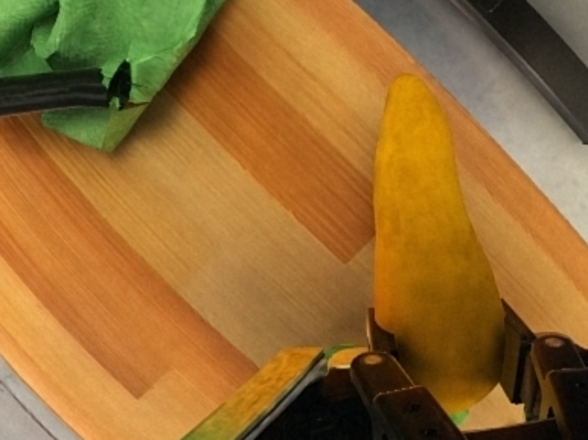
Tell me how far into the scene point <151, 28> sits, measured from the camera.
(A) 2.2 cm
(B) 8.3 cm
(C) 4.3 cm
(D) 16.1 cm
(D) 16.1 cm

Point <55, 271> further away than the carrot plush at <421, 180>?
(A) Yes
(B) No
(A) Yes

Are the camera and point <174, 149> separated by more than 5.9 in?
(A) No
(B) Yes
(B) Yes

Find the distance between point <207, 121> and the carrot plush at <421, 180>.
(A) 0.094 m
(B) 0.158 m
(A) 0.094 m

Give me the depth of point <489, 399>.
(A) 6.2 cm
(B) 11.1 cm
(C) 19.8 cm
(C) 19.8 cm

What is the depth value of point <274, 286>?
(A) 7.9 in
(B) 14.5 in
(A) 7.9 in

